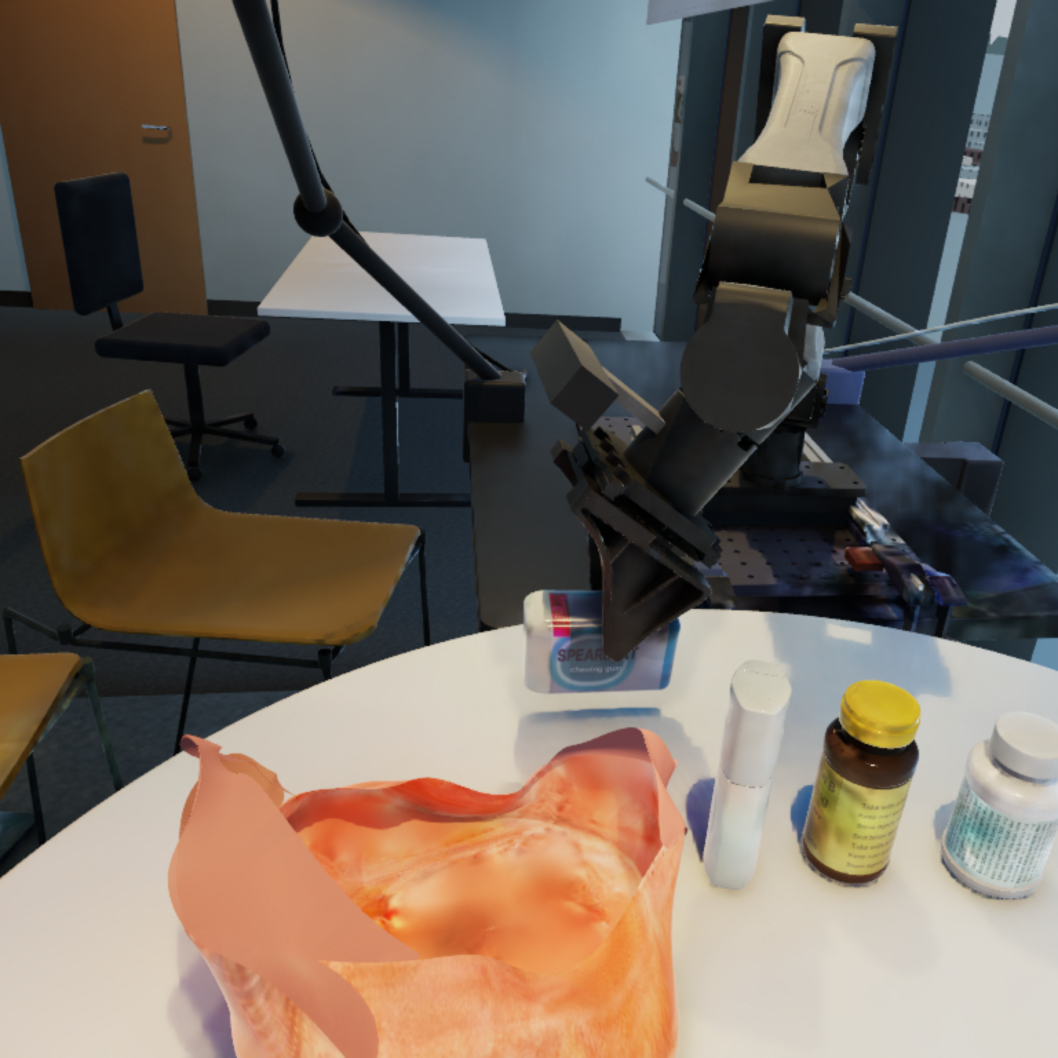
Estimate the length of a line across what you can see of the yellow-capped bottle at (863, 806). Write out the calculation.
True size ≈ 4.7 cm
Edge pixels: (813, 791), (900, 817)
Apparent size = √((900 - 813)² + (817 - 791)²) = 91 px
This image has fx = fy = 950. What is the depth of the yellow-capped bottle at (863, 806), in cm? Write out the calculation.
Depth = focal length × true size / apparent size = 950 × 4.7 / 91 = 49.1 cm
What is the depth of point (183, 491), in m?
1.605
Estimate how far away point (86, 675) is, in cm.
124.1
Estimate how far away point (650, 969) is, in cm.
42.3
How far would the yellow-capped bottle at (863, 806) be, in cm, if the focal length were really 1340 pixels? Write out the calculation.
Depth = focal length × true size / apparent size = 1340 × 4.7 / 91 = 69.2 cm
